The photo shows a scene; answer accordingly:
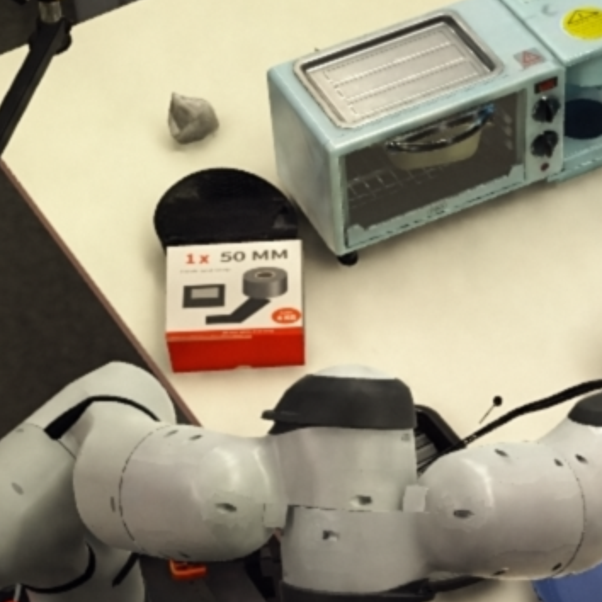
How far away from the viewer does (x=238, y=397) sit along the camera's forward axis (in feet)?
7.150

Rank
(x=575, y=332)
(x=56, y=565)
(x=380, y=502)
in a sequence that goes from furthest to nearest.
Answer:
1. (x=575, y=332)
2. (x=56, y=565)
3. (x=380, y=502)

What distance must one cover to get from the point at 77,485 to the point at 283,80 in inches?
33.18

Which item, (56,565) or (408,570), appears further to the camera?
(56,565)

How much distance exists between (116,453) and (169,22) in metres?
1.299

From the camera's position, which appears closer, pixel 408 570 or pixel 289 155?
pixel 408 570

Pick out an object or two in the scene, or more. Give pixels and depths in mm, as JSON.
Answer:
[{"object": "grey tray", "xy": [395, 51], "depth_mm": 2299}, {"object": "light blue toaster oven", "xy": [490, 140], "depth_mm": 2274}]

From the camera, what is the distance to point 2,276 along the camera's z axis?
11.403ft

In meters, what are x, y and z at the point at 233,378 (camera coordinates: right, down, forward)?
(-0.079, 0.091, 2.201)

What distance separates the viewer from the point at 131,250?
2369mm

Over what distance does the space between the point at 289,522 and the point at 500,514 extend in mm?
166

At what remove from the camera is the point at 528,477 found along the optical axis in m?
1.442

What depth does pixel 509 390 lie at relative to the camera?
215.7cm

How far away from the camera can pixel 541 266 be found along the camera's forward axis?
7.531ft

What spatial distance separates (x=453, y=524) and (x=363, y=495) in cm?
7.2

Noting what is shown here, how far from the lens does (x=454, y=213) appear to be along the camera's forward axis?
2374 mm

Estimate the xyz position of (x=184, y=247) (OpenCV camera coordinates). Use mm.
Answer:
(-143, -66, 2278)

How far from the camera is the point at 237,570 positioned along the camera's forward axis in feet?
6.743
